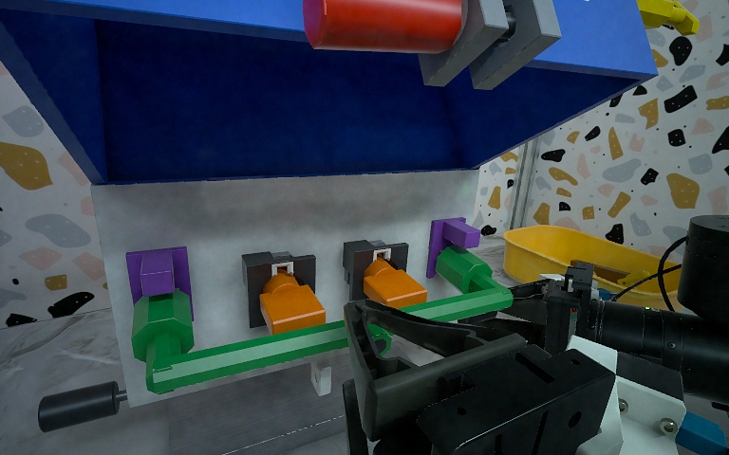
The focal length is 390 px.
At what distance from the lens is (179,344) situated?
0.193 m

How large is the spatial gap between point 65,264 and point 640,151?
0.884m

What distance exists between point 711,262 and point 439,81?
9.48 inches

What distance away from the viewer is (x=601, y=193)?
2.423 ft

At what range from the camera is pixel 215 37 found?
24.9cm

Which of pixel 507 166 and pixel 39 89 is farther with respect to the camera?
pixel 507 166

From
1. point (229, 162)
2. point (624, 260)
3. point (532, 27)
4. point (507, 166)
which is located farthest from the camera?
point (507, 166)

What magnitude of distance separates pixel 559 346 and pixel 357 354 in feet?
0.733

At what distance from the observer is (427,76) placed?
4.76 inches

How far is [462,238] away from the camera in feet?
0.912

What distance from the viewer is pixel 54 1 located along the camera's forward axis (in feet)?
0.287

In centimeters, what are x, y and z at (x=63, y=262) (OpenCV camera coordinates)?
(-36.3, 4.2, 47.0)

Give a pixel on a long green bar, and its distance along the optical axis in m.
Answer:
[153,318], 0.189 m

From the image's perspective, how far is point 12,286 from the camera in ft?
1.479

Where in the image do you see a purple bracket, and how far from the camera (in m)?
(156,265), 0.198 m

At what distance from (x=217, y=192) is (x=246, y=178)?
1.8 cm

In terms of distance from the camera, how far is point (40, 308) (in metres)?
0.472

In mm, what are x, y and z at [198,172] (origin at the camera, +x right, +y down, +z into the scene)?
(-98, -33, 230)

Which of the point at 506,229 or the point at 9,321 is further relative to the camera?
the point at 506,229
